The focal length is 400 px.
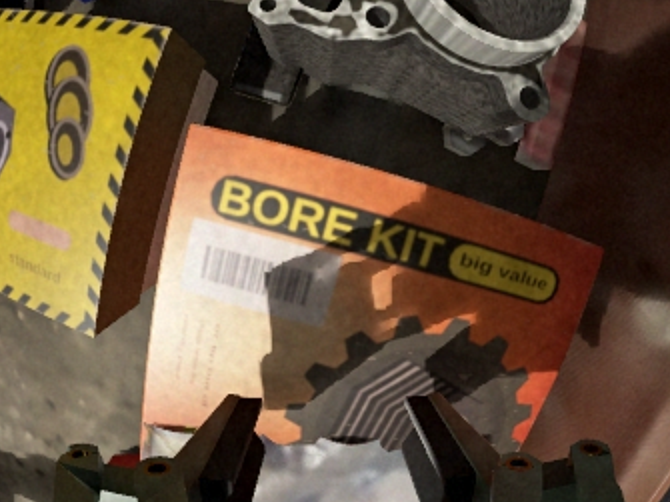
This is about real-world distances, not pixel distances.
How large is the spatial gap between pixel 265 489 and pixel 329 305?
82mm

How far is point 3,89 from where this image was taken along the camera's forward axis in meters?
0.119

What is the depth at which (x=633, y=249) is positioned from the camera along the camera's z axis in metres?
0.133

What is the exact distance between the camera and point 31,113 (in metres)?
0.122

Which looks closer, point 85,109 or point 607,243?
point 85,109

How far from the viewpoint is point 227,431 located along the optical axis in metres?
0.100

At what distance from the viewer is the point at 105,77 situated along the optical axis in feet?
0.399

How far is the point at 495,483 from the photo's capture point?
6.5 cm

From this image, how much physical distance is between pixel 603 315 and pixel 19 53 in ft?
0.872

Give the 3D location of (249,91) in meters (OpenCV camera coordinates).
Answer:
(-0.043, -0.081, 0.190)

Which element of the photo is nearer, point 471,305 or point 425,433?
point 425,433

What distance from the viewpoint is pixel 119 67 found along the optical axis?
0.398ft

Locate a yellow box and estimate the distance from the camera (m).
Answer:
(79, 157), 0.127 m

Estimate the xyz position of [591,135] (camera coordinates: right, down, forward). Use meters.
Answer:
(0.136, -0.062, 0.179)

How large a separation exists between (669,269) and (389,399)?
117 mm

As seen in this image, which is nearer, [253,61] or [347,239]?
[347,239]

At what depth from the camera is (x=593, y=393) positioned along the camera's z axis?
0.428ft

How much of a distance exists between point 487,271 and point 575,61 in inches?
5.96
